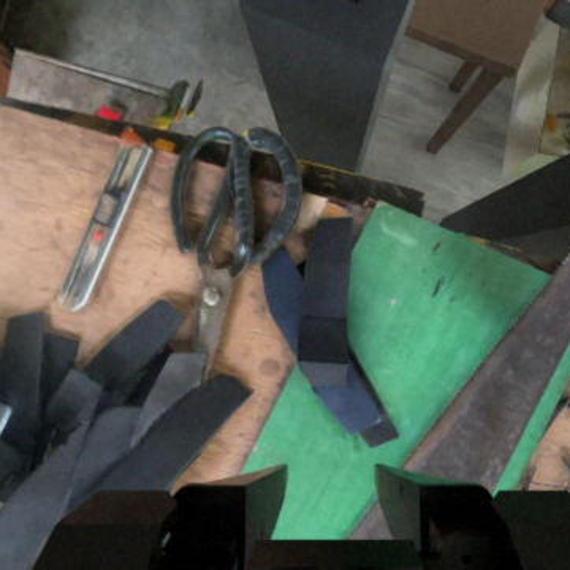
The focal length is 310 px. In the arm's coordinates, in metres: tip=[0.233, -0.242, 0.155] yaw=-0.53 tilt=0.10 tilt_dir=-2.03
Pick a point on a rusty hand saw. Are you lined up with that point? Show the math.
Rusty hand saw: at (505, 399)
Spot straight below the gripper: (329, 411)
Offset right in the image ~ 0.153 m
Offset up in the image ~ 0.011 m
Image right, in the arm's axes = (cos(yaw), sin(yaw)) = (cos(-0.53), sin(-0.53)) = (0.863, -0.506)
Image up, in the arm's axes = (-sin(yaw), cos(yaw)) = (0.506, 0.863)
Move = offset right * image right + offset up * image up = 0.153 * (0.863, -0.506) + 0.011 * (0.506, 0.863) = (0.138, -0.068) m
New position = tip + move = (0.233, -0.242) + (0.138, -0.068) = (0.371, -0.310) m
Length of the move = sqrt(0.138**2 + (-0.068)**2) = 0.154 m
Lined up (within 0.02 m)? 0.154 >= 0.02, so no
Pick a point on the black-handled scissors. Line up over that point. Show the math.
Black-handled scissors: at (212, 284)
Spot straight below the gripper: (329, 411)
Offset right in the image ~ -0.101 m
Offset up in the image ~ 0.111 m
Image right, in the arm's axes = (cos(yaw), sin(yaw)) = (cos(-0.53), sin(-0.53)) = (0.863, -0.506)
Image up, in the arm's axes = (-sin(yaw), cos(yaw)) = (0.506, 0.863)
Move = offset right * image right + offset up * image up = -0.101 * (0.863, -0.506) + 0.111 * (0.506, 0.863) = (-0.031, 0.147) m
New position = tip + move = (0.233, -0.242) + (-0.031, 0.147) = (0.202, -0.095) m
Length of the move = sqrt((-0.031)**2 + 0.147**2) = 0.150 m
Lined up to begin with (within 0.02 m)? 0.150 >= 0.02, so no
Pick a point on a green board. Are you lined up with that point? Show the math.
Green board: at (428, 336)
Spot straight below the gripper: (329, 411)
Offset right in the image ~ 0.087 m
Offset up in the image ~ 0.066 m
Image right, in the arm's axes = (cos(yaw), sin(yaw)) = (cos(-0.53), sin(-0.53)) = (0.863, -0.506)
Image up, in the arm's axes = (-sin(yaw), cos(yaw)) = (0.506, 0.863)
Move = offset right * image right + offset up * image up = 0.087 * (0.863, -0.506) + 0.066 * (0.506, 0.863) = (0.108, 0.013) m
New position = tip + move = (0.233, -0.242) + (0.108, 0.013) = (0.341, -0.229) m
Length of the move = sqrt(0.108**2 + 0.013**2) = 0.109 m
Lined up (within 0.02 m)? 0.109 >= 0.02, so no
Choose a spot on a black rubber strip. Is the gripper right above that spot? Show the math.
Black rubber strip: at (322, 271)
Spot straight below the gripper: (329, 411)
Offset right in the image ~ -0.007 m
Offset up in the image ~ 0.122 m
Image right, in the arm's axes = (cos(yaw), sin(yaw)) = (cos(-0.53), sin(-0.53)) = (0.863, -0.506)
Image up, in the arm's axes = (-sin(yaw), cos(yaw)) = (0.506, 0.863)
Move = offset right * image right + offset up * image up = -0.007 * (0.863, -0.506) + 0.122 * (0.506, 0.863) = (0.056, 0.109) m
New position = tip + move = (0.233, -0.242) + (0.056, 0.109) = (0.289, -0.133) m
Length of the move = sqrt(0.056**2 + 0.109**2) = 0.123 m
Lined up (within 0.02 m)? 0.123 >= 0.02, so no
